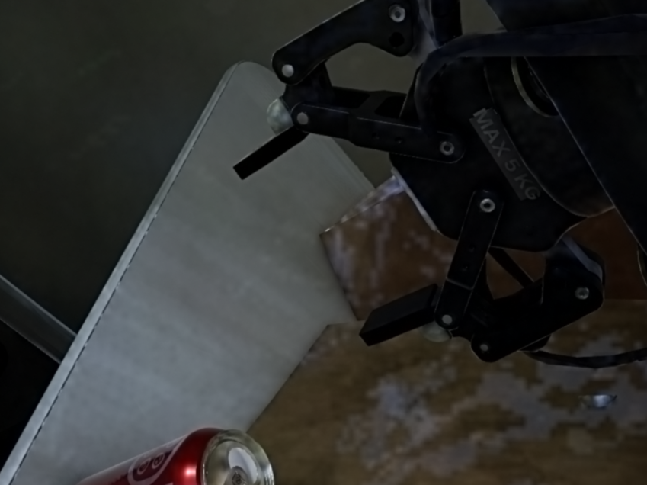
**Question:** Tell which is farther away: the spot at pixel (438,278) or the spot at pixel (41,89). Return JSON.
**Answer:** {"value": "spot at pixel (41,89)"}

**Question:** Determine the distance from the spot at pixel (41,89) to the spot at pixel (197,215). [centimeters] Return JSON.
**Answer:** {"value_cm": 47.0}

**Question:** What's the distance from my viewpoint to the spot at pixel (636,367) (centimeters)? Return JSON.
**Answer:** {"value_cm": 47.1}

**Question:** Which one is deeper in the image, the spot at pixel (66,77) or the spot at pixel (376,380)? Return JSON.
**Answer:** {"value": "spot at pixel (66,77)"}

